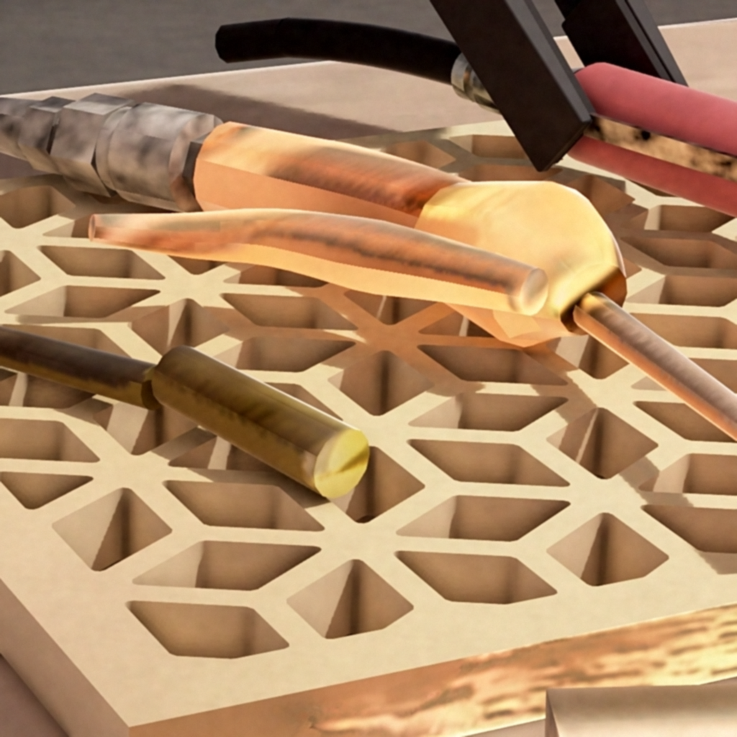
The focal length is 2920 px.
Query: Does the spot at (188, 645) or the orange air blow gun at (537, 238) sit farther from the camera?
Result: orange air blow gun at (537, 238)
Query: Find the distance between the yellow cylinder at (263, 415) and the camera. In centimetres, please.
Result: 59.3
Query: Tell me which of the spot at (507, 541) and the spot at (618, 22) sits nearer to the lens.
Result: spot at (507, 541)
Query: For this image, is the camera closer to the spot at (668, 684) or not, when compared with the spot at (312, 206)?
Result: Yes.
Query: What is the depth value of the spot at (443, 429)? In centimetres, please.
Result: 62.6
Query: Tell me if the spot at (363, 463) is beyond 100 cm from the camera.
Result: No.
